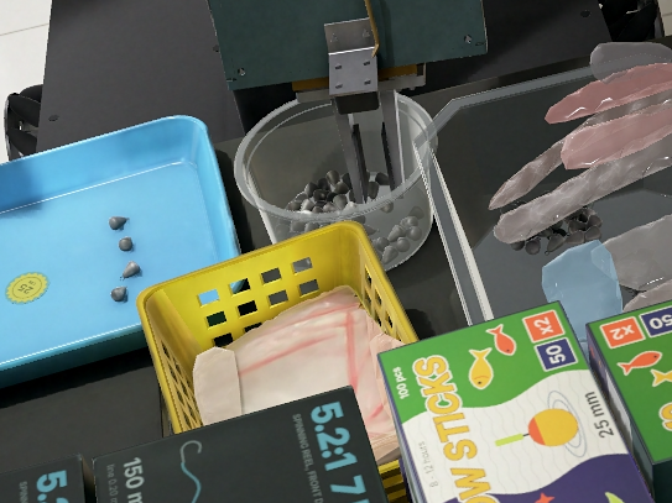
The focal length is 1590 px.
**Which object lies further away from the lens, the colorful box at (464, 426) or the surface at (130, 250)?**
The surface at (130, 250).

**I'd like the distance from the camera to the yellow basket at (328, 252).**
870 mm.

**quick check: the surface at (649, 8) or the surface at (667, 367) closer to cam?**
The surface at (667, 367).

**How far is the surface at (463, 478) from where the picture was taken?**
581 mm.

**From this vantage point, how far off is the surface at (6, 426)?**
904 mm.

**At what distance from the camera does the surface at (218, 146) appear?**
1060 mm.

**camera to the surface at (57, 350) distance pls**
898 mm.

